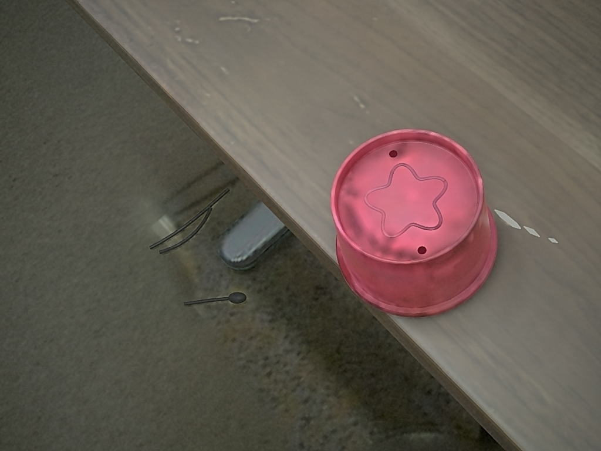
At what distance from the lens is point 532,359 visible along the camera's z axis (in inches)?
14.05

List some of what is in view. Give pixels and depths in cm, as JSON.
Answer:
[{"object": "pink round container", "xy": [405, 263], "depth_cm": 33.7}]

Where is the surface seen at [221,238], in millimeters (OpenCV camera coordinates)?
(-119, 19, 1375)

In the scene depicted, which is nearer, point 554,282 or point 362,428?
point 554,282

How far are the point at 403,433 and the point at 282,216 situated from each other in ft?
2.840

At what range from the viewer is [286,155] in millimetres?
421

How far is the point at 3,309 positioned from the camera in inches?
56.42

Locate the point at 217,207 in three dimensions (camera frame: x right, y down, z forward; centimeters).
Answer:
(-13.1, -2.8, 143.8)

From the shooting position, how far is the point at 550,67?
1.357 ft

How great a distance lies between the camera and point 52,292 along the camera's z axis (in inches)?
56.26

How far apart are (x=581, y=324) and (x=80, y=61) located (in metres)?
1.406

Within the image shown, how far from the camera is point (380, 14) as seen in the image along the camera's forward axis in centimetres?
44.6

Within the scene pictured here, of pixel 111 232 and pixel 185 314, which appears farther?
pixel 111 232

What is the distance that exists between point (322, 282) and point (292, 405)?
18.7 cm

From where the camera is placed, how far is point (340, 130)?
0.421 metres

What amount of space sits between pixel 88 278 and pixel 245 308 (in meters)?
0.264

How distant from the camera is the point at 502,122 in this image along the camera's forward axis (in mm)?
406
